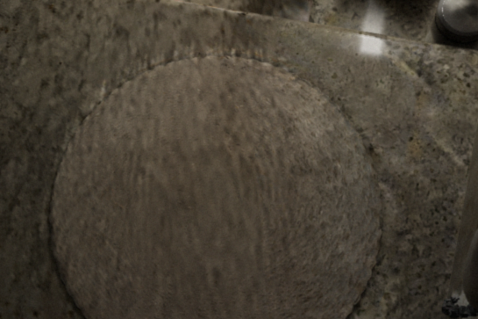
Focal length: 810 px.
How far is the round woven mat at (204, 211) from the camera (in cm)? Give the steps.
True size ≈ 39.3 cm
Edge pixels: (68, 143), (363, 291)
Apparent size = √((363 - 68)² + (291 - 143)²) = 330 px
Depth = focal length · true size / apparent size = 810 · 39.3 / 330 = 96.5 cm
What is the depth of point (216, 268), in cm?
93.8
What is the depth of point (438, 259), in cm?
90.8
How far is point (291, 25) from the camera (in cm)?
100.5
